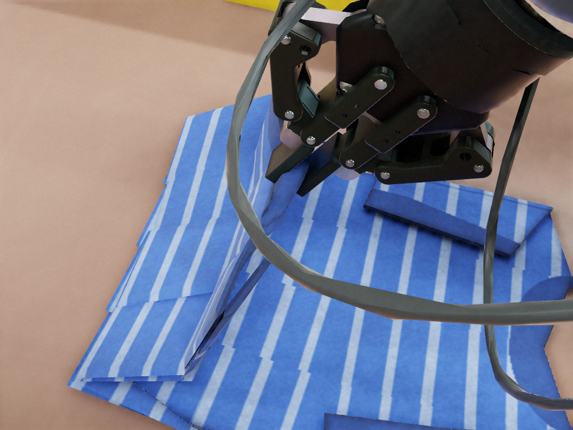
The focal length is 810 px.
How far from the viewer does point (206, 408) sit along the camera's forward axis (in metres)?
0.50

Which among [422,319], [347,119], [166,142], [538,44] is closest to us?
[422,319]

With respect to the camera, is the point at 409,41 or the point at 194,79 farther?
the point at 194,79

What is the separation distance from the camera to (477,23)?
1.005ft

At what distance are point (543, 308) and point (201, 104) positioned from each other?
0.56 metres

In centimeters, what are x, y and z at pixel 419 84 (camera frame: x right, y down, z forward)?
(6.0, -5.9, 36.8)

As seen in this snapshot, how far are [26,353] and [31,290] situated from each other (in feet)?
0.15

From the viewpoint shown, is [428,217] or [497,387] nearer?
[497,387]

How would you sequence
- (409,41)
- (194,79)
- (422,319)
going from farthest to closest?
(194,79), (409,41), (422,319)

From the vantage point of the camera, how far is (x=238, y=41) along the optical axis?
715 millimetres

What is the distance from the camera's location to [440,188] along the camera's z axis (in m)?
0.62

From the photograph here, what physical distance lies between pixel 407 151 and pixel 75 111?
324 mm

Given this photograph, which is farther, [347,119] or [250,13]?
[250,13]

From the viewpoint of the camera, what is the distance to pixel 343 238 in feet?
1.93

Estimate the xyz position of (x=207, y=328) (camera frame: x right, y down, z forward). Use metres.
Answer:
(-0.041, 0.058, 0.419)

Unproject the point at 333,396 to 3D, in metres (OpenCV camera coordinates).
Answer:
(0.029, 0.114, 0.513)

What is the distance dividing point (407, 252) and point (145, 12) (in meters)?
0.33

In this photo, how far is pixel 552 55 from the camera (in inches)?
12.24

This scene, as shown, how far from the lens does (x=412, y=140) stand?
0.42 metres

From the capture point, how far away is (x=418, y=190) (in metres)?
0.61

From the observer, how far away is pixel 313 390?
1.685ft

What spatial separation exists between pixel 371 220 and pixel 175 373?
205 mm

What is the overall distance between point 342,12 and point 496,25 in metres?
0.08
